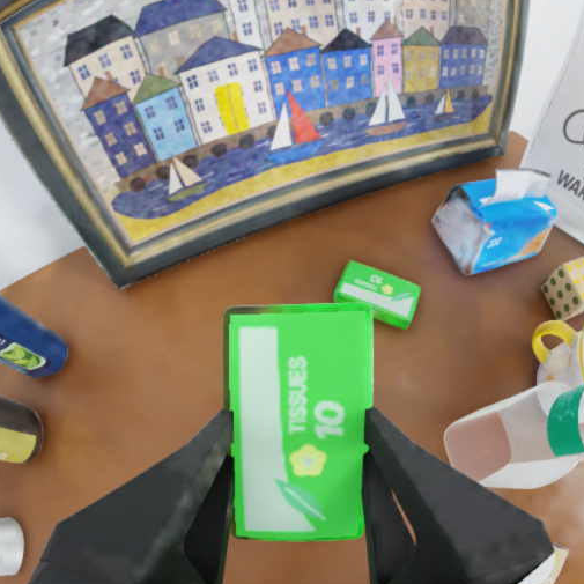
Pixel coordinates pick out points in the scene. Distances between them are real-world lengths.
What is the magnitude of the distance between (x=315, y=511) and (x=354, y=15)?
378mm

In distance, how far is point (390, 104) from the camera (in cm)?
33.3

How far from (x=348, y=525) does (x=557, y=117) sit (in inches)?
18.18

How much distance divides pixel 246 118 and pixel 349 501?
31.7 cm

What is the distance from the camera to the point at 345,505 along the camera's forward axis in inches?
3.68

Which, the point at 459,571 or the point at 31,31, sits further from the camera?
the point at 31,31

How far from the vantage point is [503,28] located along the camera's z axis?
10.97 inches

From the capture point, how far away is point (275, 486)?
94mm

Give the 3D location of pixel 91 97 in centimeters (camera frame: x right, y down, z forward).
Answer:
(-16.9, -17.0, 21.2)

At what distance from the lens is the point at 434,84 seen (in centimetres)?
32.8

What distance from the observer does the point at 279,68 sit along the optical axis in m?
0.263

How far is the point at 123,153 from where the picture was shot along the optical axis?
0.865 feet

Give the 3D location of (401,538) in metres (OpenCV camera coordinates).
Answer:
(0.034, 0.072, 0.075)

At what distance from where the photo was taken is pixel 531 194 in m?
0.302

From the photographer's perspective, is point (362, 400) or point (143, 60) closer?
point (362, 400)

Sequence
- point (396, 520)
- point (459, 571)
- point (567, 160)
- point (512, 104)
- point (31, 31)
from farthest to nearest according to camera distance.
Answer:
point (512, 104) → point (567, 160) → point (31, 31) → point (396, 520) → point (459, 571)

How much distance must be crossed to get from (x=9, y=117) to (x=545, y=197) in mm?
554
